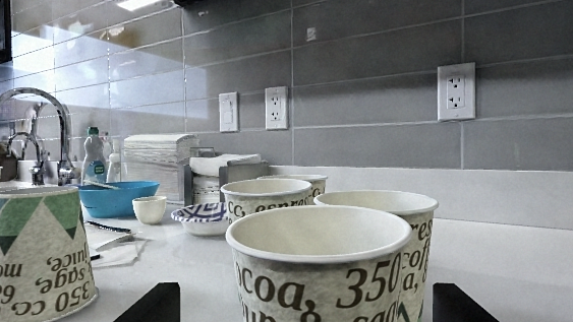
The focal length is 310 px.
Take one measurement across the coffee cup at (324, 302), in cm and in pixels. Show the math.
Real span ~ 6.7 cm
Edge pixels: (241, 302), (398, 302)
Span in the image = 398 - 241 = 157 px
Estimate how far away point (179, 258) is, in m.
0.432
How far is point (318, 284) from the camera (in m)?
0.114
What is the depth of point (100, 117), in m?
1.220
